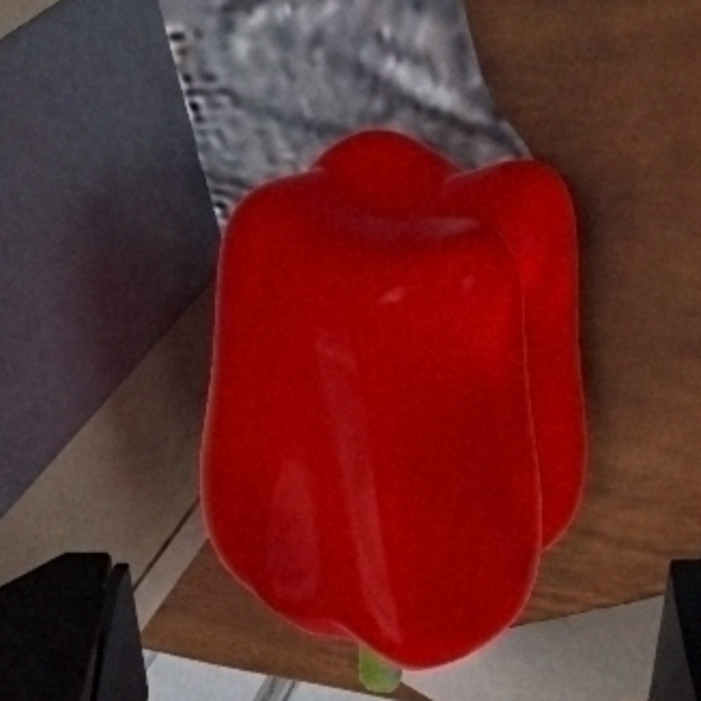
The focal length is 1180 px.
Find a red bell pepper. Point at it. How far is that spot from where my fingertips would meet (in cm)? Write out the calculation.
Where the fingertips would meet: at (397, 621), depth ~ 11.9 cm
Red bell pepper: at (459, 388), depth ~ 12.8 cm
Forward = object depth - fingertip depth = 12.8 - 11.9 = 0.9 cm
Right of the fingertips ~ 0.7 cm
Down from the fingertips ~ -2.3 cm
Straight-line distance = sqrt(forward**2 + right**2 + down**2) = sqrt(0.9**2 + 0.7**2 + (-2.3)**2) = 2.6 cm
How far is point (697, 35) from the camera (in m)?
0.133
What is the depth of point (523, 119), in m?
0.148
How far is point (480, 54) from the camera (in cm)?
14.5
